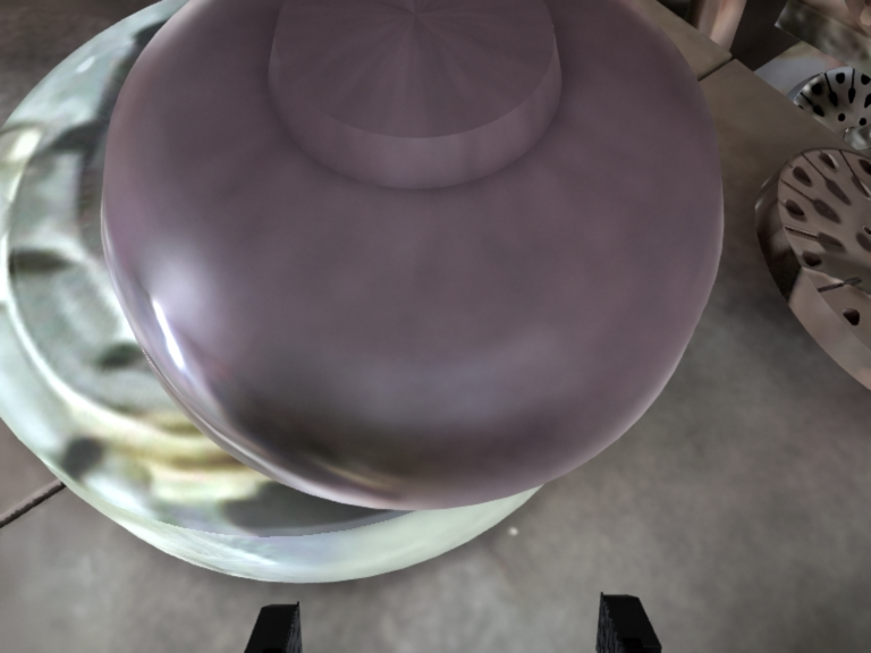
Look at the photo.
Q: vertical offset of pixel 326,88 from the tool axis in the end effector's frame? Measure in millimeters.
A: up 123
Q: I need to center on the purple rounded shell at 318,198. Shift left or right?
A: left
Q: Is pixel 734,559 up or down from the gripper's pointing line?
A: down
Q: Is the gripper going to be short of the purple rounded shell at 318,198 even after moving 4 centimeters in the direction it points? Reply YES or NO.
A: NO
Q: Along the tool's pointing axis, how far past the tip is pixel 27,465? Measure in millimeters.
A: 126
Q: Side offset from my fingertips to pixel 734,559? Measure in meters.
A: right 0.118
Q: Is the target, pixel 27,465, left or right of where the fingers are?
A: left
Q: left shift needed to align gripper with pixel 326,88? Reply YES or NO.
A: YES
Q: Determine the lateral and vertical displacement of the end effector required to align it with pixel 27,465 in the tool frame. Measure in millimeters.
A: left 177; down 26
